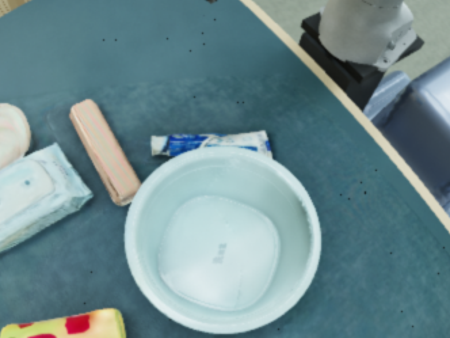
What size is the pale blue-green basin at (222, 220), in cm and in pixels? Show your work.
True size ≈ 25.2 cm
Edges: (125, 240), (320, 240)
Size in the image = 320 - 125 = 195 px
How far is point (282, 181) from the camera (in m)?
0.603
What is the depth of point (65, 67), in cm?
74.6
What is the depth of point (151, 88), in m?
0.740
